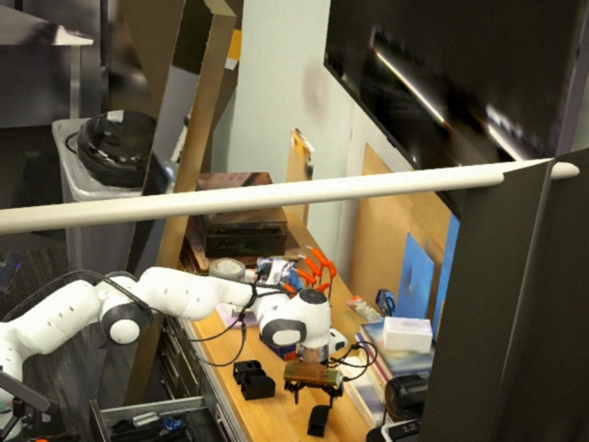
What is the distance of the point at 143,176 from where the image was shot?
501.8cm

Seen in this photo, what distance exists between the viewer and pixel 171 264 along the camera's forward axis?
4.20m

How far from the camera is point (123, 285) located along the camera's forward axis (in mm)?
3299

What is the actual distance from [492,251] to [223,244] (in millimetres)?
2025

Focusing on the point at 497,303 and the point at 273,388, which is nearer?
the point at 497,303

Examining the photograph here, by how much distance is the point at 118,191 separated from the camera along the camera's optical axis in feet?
16.57

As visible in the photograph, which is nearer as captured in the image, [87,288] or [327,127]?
[87,288]

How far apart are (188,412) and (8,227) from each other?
6.955 ft

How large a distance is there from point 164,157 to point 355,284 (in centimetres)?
112.2

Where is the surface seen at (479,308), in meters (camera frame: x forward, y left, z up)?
(2.248, -0.301, -0.141)

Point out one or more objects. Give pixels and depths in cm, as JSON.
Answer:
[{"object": "drawer", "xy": [216, 414], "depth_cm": 382.1}, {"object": "small white box", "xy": [405, 340], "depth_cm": 362.2}]

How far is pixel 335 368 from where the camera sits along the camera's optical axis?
3.85m

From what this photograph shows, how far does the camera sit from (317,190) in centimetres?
204.0

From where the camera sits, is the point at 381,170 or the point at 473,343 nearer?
the point at 473,343

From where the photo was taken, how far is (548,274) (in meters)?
2.29

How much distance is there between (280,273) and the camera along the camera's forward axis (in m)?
4.00

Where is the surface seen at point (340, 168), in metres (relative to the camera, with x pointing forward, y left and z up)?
(5.080, -0.171, 0.191)

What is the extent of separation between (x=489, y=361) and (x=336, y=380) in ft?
3.73
